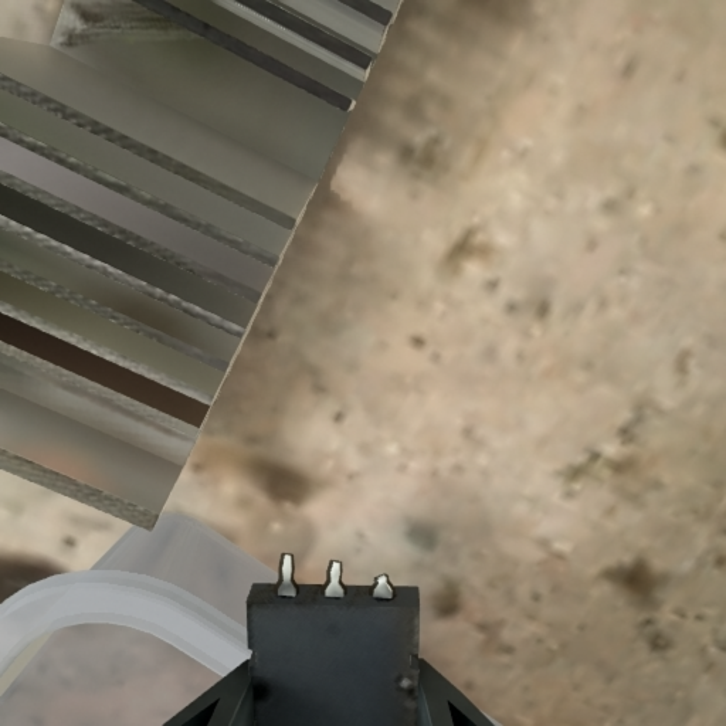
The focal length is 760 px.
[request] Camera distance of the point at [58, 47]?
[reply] 5 inches
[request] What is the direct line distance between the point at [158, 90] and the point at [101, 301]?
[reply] 2 inches
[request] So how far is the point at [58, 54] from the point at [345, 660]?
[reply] 4 inches
